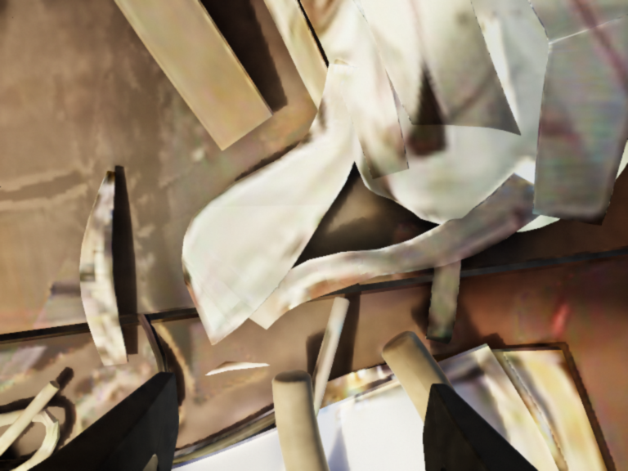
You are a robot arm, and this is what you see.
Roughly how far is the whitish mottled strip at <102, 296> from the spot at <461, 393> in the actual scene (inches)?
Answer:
roughly 4.7 in
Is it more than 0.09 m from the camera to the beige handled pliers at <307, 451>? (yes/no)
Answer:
Yes
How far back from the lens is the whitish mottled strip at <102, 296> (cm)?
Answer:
Its depth is about 18.7 cm.
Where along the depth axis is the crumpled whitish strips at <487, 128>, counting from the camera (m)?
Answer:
About 0.158 m from the camera.
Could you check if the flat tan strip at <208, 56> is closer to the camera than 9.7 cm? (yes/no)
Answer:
No
